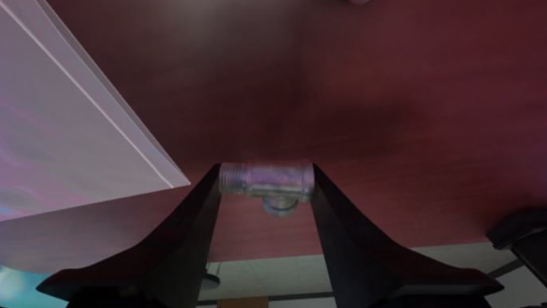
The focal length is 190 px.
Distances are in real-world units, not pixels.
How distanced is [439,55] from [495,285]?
0.114 metres

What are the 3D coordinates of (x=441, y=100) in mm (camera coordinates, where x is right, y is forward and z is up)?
(111, 133, 36)

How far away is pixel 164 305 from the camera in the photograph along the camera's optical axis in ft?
0.202

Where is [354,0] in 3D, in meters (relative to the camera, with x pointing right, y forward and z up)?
(0.032, 0.077, 0.063)

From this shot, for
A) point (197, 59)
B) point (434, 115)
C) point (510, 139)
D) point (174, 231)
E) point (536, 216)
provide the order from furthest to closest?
1. point (536, 216)
2. point (510, 139)
3. point (434, 115)
4. point (197, 59)
5. point (174, 231)

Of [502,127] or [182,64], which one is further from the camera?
[502,127]

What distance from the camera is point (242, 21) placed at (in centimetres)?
9.1

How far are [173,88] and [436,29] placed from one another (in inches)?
5.87

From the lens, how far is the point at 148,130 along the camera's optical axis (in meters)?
0.129

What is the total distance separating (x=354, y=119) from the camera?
137mm

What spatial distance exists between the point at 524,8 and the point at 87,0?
0.211 metres

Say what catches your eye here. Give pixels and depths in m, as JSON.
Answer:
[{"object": "silver pipe fitting", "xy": [258, 180], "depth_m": 0.104}]

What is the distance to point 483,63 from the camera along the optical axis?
118mm

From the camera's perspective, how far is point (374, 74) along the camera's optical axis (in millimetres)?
117

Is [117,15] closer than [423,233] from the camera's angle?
Yes

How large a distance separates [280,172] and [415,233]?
272 millimetres

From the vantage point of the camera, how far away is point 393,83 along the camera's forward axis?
121 mm

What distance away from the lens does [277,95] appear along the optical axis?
120 millimetres
